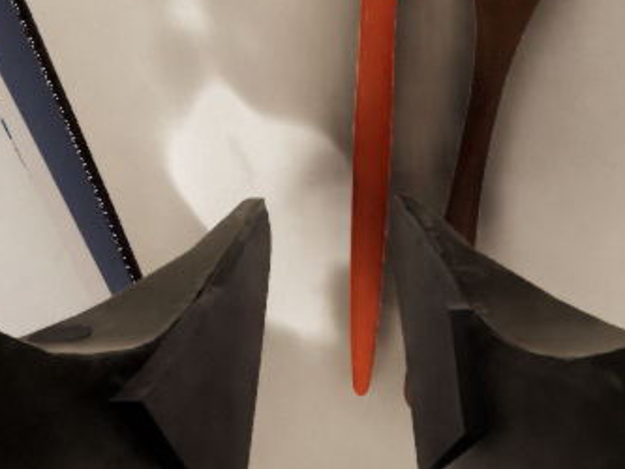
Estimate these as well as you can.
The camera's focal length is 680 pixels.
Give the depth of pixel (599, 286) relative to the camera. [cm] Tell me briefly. It's 17.1 centimeters away.
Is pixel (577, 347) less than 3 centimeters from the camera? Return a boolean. False
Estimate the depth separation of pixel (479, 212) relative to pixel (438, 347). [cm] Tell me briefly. 6.5 centimeters more distance.
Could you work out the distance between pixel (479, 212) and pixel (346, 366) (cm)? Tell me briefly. Straight line: 5.5 centimeters.
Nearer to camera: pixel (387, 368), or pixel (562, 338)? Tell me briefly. It's pixel (562, 338).
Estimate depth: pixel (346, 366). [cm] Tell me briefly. It's about 18.3 centimeters away.
